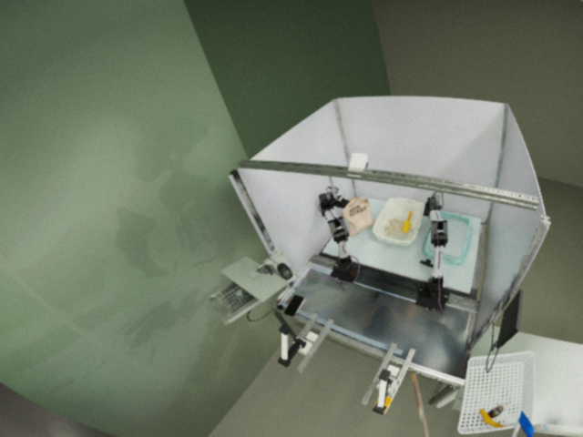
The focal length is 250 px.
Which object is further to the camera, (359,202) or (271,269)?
(359,202)

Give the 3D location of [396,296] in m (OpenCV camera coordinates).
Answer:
(0.645, 0.477, 1.421)

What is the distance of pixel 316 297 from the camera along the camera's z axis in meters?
1.610

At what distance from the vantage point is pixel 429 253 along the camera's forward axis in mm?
1551

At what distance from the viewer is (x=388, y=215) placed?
6.461ft

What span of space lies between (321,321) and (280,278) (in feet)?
1.259

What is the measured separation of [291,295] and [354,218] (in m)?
0.744

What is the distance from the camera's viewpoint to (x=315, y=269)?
1.789 meters

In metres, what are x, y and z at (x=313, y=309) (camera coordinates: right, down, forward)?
(0.142, 0.577, 1.547)

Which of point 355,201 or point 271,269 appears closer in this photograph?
point 271,269

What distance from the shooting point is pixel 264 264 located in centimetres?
142.8

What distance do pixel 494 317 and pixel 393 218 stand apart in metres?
1.238

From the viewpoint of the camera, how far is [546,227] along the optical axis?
0.436 metres

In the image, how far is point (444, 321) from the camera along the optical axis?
118.3cm

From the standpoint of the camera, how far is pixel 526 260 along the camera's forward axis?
530mm

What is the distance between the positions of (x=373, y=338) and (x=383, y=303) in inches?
9.27

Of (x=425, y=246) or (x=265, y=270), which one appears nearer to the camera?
(x=265, y=270)
